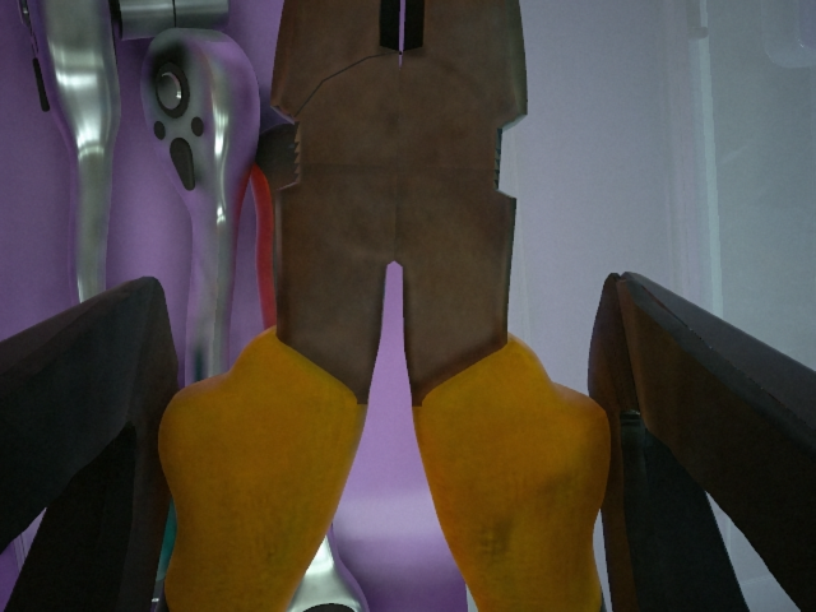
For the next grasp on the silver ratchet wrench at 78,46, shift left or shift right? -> Left.
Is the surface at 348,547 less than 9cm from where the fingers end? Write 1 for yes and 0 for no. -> 0
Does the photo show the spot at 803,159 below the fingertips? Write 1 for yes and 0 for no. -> 0.
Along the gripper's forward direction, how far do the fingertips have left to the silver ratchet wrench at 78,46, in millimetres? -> ~100mm.
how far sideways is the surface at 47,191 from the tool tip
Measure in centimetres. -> 8.3cm left.
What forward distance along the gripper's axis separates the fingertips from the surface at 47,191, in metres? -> ~0.107m.
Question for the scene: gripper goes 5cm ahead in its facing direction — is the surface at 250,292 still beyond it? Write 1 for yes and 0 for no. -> 1
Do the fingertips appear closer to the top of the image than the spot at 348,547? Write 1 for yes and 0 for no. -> 1.
